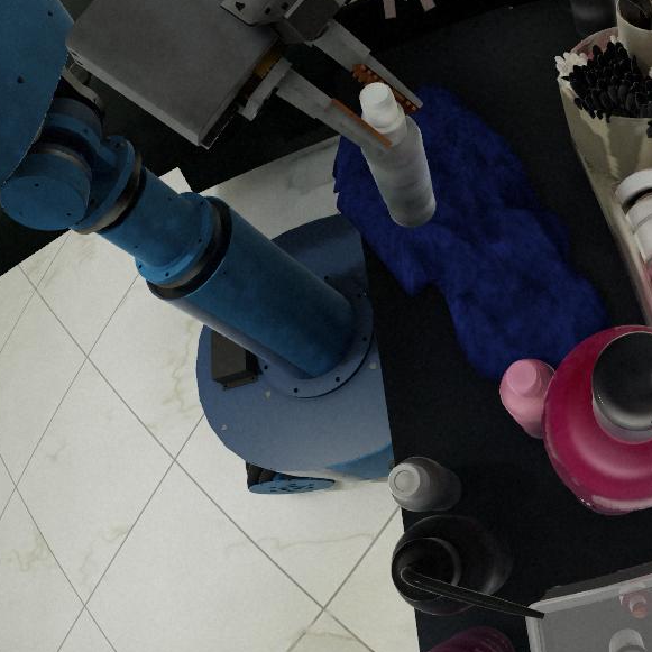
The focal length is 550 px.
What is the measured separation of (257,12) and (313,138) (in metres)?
1.308

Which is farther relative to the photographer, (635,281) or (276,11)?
(635,281)

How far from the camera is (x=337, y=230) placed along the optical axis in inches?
43.61

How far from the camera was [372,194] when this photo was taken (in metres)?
0.463

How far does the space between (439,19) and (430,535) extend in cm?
51.1

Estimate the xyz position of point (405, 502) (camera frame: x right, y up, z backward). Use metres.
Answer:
(0.048, -0.107, -0.320)

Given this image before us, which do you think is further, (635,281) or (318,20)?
(635,281)

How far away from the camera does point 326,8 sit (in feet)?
0.690

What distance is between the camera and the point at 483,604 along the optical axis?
8.00 inches

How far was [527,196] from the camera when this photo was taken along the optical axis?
1.325ft

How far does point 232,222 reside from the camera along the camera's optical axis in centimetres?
71.2

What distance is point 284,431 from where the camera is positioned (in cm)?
100.5

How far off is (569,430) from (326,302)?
758 millimetres

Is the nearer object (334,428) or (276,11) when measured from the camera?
(276,11)

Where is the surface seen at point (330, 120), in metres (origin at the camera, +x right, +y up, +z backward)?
(0.002, 0.105, -0.267)

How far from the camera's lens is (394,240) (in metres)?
0.438

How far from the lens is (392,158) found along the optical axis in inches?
11.33

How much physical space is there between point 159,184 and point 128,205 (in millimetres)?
53

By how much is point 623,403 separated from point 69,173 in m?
0.524

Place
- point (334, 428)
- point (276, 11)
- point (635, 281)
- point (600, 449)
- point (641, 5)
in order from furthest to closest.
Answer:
point (334, 428) > point (635, 281) > point (641, 5) > point (276, 11) > point (600, 449)

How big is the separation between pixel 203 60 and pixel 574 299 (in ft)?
0.918

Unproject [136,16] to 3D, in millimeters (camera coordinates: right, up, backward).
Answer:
(-88, 142, -216)

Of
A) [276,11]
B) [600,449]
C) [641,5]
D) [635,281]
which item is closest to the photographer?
[600,449]
